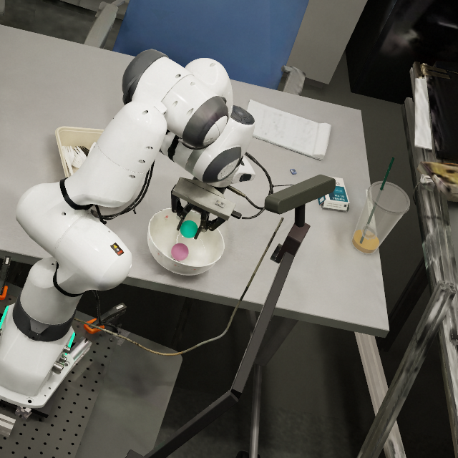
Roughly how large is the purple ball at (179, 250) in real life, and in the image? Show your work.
Real size ≈ 4.0 cm
Edges: (179, 243), (179, 261)
Size in the image = 261 − 243 = 18 px
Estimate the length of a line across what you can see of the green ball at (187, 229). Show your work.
Real size ≈ 4.0 cm
Edges: (184, 237), (192, 221)
Size in the image = √((192 − 184)² + (237 − 221)²) = 18 px
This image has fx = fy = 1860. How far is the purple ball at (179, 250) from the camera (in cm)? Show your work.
Depth = focal length × real size ÷ size in the image = 1860 × 4.0 ÷ 18 = 413.3 cm
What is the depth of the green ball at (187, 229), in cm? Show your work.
Depth = focal length × real size ÷ size in the image = 1860 × 4.0 ÷ 18 = 413.3 cm
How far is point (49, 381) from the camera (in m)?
3.691
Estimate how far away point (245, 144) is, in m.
3.892
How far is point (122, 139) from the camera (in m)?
3.394
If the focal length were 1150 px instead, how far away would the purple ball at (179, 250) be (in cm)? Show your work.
Depth = focal length × real size ÷ size in the image = 1150 × 4.0 ÷ 18 = 255.6 cm
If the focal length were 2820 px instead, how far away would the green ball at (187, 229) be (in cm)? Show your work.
Depth = focal length × real size ÷ size in the image = 2820 × 4.0 ÷ 18 = 626.7 cm
